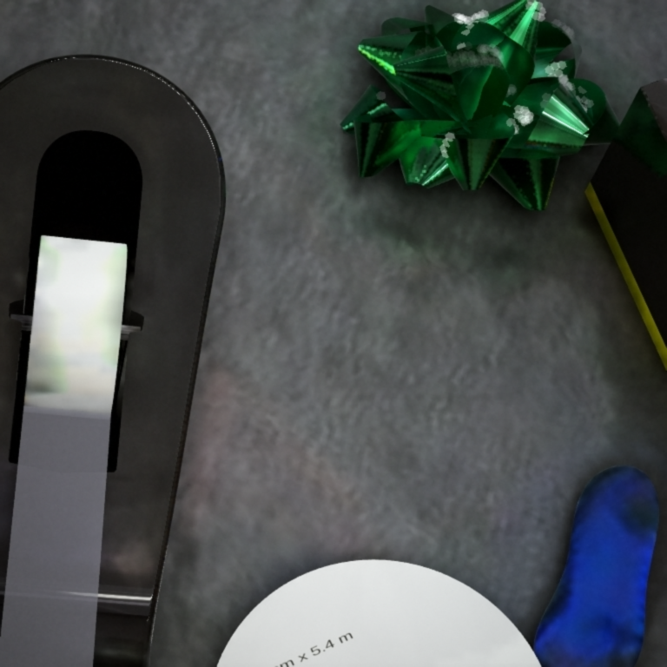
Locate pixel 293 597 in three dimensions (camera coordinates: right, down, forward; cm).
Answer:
(-0.9, 6.2, 57.2)

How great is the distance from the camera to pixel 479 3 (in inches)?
26.41

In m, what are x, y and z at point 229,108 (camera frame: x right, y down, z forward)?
(-0.027, -0.059, 0.645)

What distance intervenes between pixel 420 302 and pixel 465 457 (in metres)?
0.043

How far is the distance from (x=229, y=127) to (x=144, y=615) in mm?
155

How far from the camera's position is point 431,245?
0.638 metres

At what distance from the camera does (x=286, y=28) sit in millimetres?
658

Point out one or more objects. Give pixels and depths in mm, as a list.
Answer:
- green bow (510, 120): 631 mm

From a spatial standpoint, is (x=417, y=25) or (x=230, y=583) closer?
(x=230, y=583)

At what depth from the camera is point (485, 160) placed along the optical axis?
2.028ft

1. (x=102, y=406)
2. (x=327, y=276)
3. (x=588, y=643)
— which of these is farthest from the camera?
(x=327, y=276)

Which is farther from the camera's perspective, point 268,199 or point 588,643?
point 268,199

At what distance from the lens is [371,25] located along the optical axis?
66.3 centimetres

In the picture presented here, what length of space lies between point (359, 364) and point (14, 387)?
0.106m

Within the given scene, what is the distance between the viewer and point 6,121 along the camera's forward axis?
56.2 centimetres

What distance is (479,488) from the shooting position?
61.2 cm

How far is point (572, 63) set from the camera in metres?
0.659

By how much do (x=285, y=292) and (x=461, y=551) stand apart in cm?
8.1
